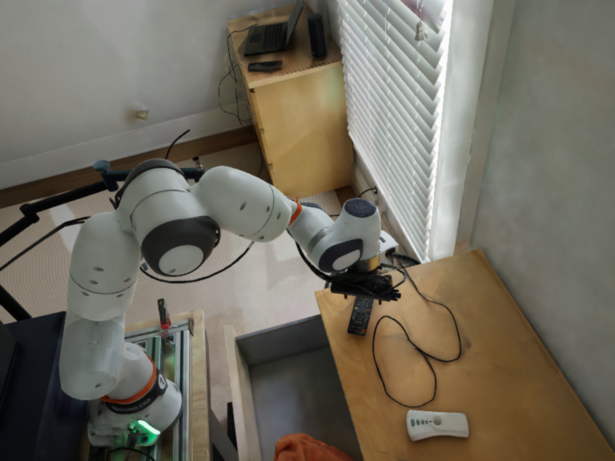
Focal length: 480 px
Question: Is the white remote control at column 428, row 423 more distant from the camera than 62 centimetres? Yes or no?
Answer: yes

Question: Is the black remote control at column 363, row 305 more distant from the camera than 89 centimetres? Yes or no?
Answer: yes

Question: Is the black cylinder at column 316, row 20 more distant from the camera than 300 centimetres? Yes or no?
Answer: no

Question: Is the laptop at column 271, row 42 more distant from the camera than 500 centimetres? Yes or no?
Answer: no

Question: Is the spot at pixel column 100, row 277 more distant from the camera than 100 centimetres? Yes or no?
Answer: no

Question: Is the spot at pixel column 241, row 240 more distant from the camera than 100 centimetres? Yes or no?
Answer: yes

